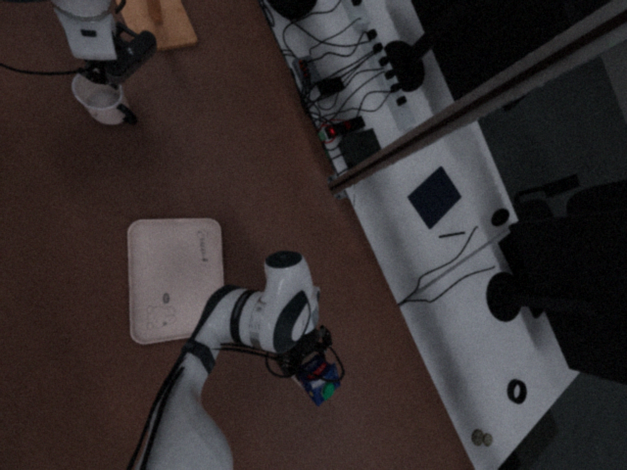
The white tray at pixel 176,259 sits 75.6 centimetres from the camera.
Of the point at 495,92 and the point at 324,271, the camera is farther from the point at 324,271.
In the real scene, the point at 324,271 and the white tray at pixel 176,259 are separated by 42.4 centimetres, point to point.
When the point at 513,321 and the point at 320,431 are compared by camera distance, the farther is the point at 513,321.
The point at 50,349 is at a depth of 65.1 centimetres.
